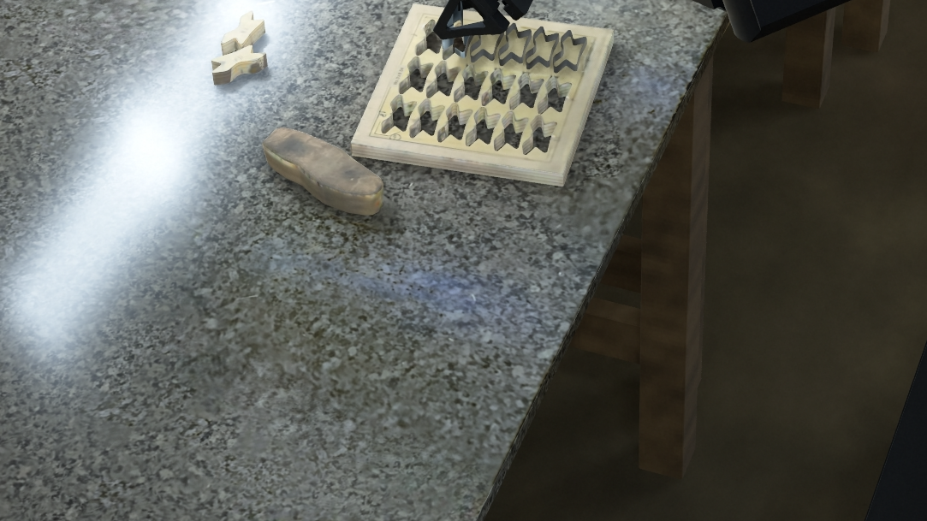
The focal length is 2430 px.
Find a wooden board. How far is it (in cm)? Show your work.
Pixel: (577, 61)
Endpoints: (380, 77), (590, 108)
Apparent span = sqrt((590 - 380)^2 + (108 - 77)^2) = 212 px
Real span: about 21.7 cm
Depth = focal length * real span / apparent span = 2430 * 21.7 / 212 = 248.7 cm
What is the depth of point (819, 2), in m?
2.114
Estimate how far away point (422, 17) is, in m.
2.523
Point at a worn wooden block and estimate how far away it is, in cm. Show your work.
Pixel: (318, 174)
Endpoints: (309, 192), (339, 148)
Apparent span = sqrt((339 - 309)^2 + (192 - 148)^2) = 53 px
Real span: about 5.2 cm
Depth = focal length * real span / apparent span = 2430 * 5.2 / 53 = 238.4 cm
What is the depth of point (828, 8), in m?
2.135
